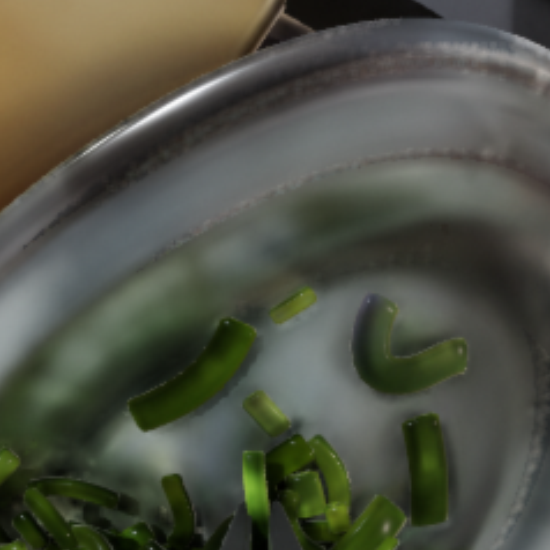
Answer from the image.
Input: What's the distance from my viewpoint to the spot at pixel (225, 329)? Roughly is fine. Tell me briefly.
Output: The depth is 5 inches.
Input: Is the distance from the camera to the spot at pixel (100, 259) smaller than the distance from the camera to the spot at pixel (532, 472)?
Output: Yes.
Input: I want to know how far the spot at pixel (384, 440) is from the camera. Roughly is fine. Tell me briefly.
Output: The spot at pixel (384, 440) sits about 5 inches away.
Input: Estimate how far from the lens the spot at pixel (239, 40) is. Roughly is fine. Tell me briefly.
Output: Roughly 4 inches.
Input: Checking: how far is the spot at pixel (266, 15) from my camera right now? Roughly is fine. Tell me briefly.
Output: Roughly 4 inches.
Input: Depth to the spot at pixel (366, 375), please. Roughly is fine. Tell me briefly.
Output: The depth is 5 inches.
